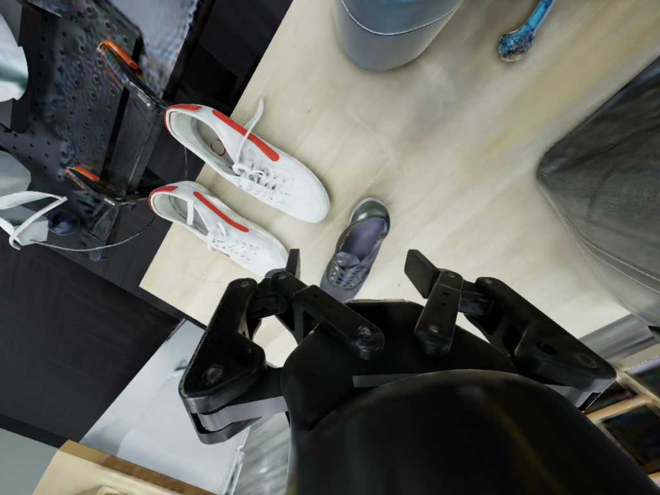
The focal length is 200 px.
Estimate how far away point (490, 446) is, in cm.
2.9
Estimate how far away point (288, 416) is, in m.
0.066
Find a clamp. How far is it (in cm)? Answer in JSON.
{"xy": [129, 83], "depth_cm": 27.8}
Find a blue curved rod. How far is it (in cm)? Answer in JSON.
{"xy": [514, 50], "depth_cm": 24.4}
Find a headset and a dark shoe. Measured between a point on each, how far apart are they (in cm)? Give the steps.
Headset: at (13, 189), depth ≈ 34.2 cm
Dark shoe: at (347, 280), depth ≈ 34.2 cm
Gap across the image ≈ 59.1 cm
Depth gap = 34.2 - 34.2 = 0.0 cm
Total distance = sqrt(gap across the image^2 + depth gap^2) = sqrt(59.1^2 + 0.0^2) = 59.1 cm
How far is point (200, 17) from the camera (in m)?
0.283
